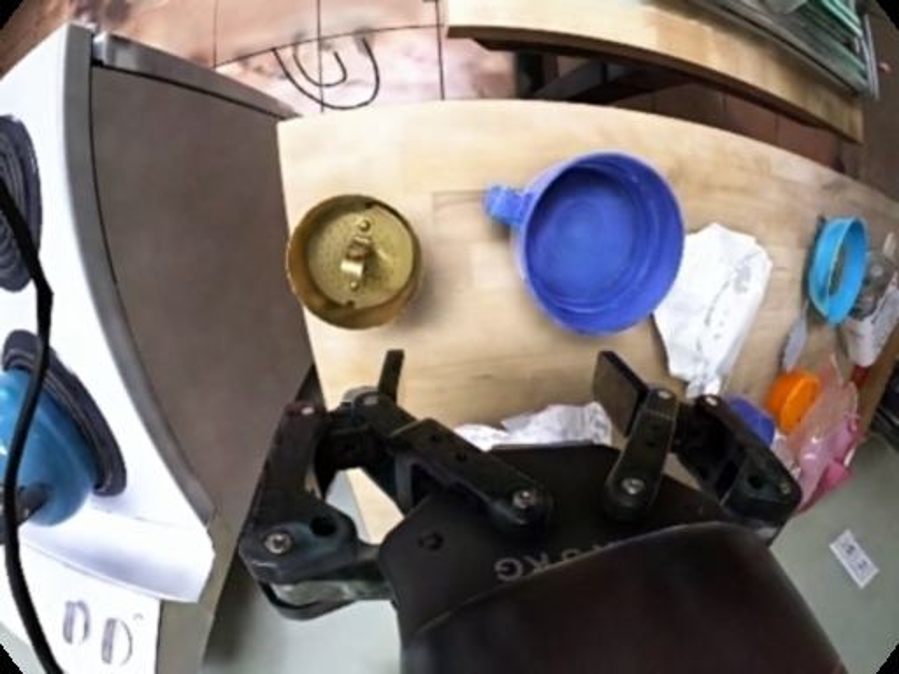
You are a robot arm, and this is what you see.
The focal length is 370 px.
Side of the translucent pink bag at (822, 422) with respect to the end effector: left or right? right
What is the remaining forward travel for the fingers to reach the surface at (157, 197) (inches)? around 7.9 in
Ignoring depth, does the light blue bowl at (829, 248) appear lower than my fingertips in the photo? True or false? false
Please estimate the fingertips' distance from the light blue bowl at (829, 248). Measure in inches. around 14.0 in
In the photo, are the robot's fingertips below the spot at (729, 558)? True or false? false
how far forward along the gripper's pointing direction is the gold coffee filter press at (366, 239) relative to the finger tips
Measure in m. around 0.041 m
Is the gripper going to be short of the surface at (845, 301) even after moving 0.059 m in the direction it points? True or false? true
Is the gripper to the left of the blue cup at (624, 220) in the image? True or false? true
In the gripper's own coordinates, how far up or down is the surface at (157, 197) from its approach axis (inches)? up: 4.0 in
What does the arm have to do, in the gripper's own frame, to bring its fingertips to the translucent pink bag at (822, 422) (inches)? right: 15.7 in / down: 4.5 in / forward: 1.5 in
